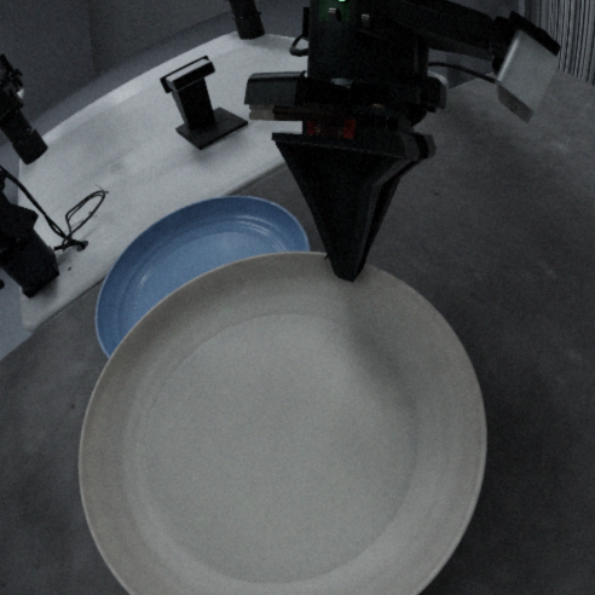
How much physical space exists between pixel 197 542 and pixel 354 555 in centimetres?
7.5

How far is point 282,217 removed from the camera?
33.6cm

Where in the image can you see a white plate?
(341, 415)

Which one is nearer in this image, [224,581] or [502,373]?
[224,581]

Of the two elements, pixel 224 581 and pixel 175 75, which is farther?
pixel 175 75

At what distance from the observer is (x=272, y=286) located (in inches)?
8.78

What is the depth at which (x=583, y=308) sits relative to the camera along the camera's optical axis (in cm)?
24.4

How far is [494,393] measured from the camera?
22.7 centimetres

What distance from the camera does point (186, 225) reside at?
37.4 cm

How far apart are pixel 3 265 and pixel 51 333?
101 mm

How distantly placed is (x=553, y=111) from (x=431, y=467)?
0.517 metres

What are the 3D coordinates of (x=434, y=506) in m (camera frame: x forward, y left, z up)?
(0.137, -0.059, -0.087)

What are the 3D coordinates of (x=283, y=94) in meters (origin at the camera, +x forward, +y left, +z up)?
(0.096, 0.003, 0.056)

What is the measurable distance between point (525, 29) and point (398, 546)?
204 millimetres

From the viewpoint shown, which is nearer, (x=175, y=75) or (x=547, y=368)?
(x=547, y=368)

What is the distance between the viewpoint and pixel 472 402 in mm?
149

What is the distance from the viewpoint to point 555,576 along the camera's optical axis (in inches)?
5.78

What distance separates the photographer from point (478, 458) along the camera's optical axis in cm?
13.2
